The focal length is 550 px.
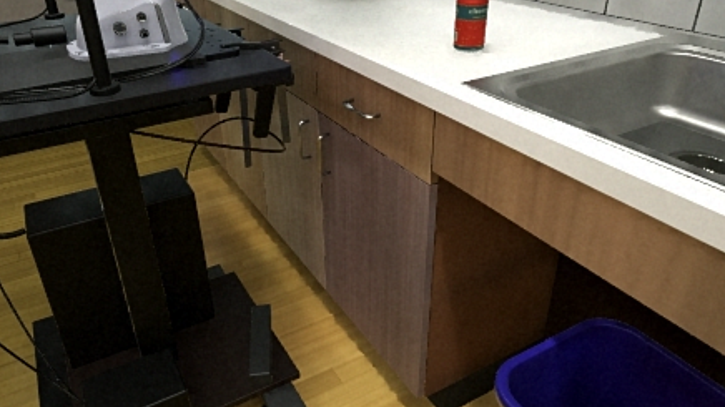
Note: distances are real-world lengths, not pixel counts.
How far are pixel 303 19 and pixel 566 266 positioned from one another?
0.841 m

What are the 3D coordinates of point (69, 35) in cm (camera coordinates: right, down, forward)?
(-65.5, -37.5, 118.1)

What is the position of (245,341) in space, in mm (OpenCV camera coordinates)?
(-300, 347, 1414)

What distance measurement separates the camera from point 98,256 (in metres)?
1.231

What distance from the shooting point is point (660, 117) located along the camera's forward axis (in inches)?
41.53

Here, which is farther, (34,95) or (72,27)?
(72,27)

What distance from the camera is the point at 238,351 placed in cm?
138.5

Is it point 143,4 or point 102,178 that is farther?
point 102,178

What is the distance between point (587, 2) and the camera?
4.239 ft

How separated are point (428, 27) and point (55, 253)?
3.100 ft

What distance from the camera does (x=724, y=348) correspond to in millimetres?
610

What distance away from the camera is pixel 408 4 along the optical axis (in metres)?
1.417

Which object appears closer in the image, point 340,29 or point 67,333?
point 340,29

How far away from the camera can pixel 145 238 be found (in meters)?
1.167

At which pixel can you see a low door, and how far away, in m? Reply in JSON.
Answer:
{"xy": [374, 236], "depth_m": 1.235}

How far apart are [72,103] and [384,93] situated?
1.753 feet

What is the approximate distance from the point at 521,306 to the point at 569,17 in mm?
671

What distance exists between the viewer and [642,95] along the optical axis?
103.6 centimetres
